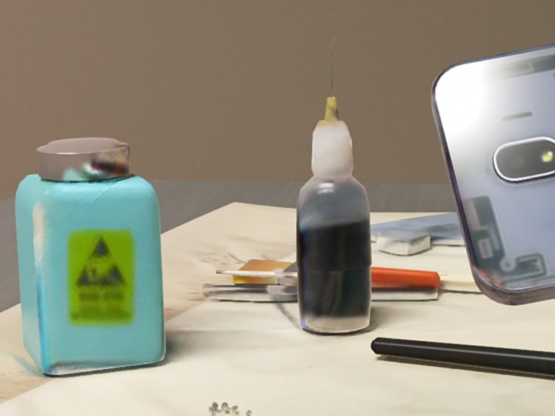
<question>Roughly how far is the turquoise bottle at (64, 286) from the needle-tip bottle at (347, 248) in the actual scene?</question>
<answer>About 13.7 cm.</answer>
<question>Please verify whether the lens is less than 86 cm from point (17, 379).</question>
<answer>Yes.</answer>
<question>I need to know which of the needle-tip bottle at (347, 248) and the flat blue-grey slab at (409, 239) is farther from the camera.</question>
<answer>The flat blue-grey slab.</answer>
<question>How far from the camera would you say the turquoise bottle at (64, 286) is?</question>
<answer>About 62.8 cm.</answer>
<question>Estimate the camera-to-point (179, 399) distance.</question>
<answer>About 59.9 cm.</answer>
